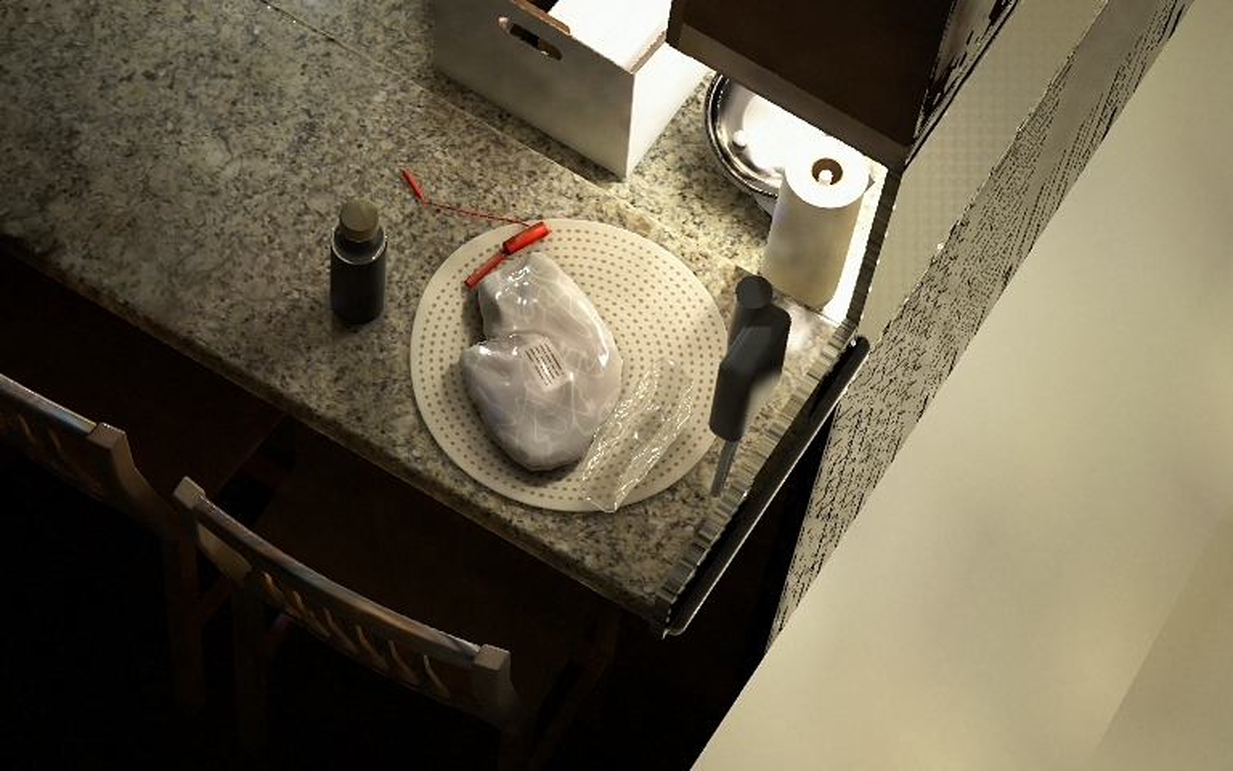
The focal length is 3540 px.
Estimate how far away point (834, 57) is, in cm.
407.0
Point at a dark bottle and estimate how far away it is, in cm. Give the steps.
Position in the image: (352, 265)
Edge pixels: (330, 271), (386, 271)
Size in pixels = 386 - 330 = 56 px
True size ~ 7.1 cm
Depth = focal length * true size / size in pixels = 3540 * 7.1 / 56 = 448.8 cm
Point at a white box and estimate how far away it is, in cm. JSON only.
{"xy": [620, 105], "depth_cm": 470.0}
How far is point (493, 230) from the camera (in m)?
4.657
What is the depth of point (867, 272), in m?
4.413
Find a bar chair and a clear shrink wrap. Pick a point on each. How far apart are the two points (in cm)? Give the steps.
Bar chair: at (490, 603), depth ~ 479.0 cm
Clear shrink wrap: at (670, 413), depth ~ 442.0 cm
Offset across the image ~ 35.2 cm
Depth offset = 479.0 - 442.0 = 37.0 cm
Straight-line distance = sqrt(offset across the image**2 + depth offset**2) = sqrt(35.2**2 + 37.0**2) = 51.1 cm
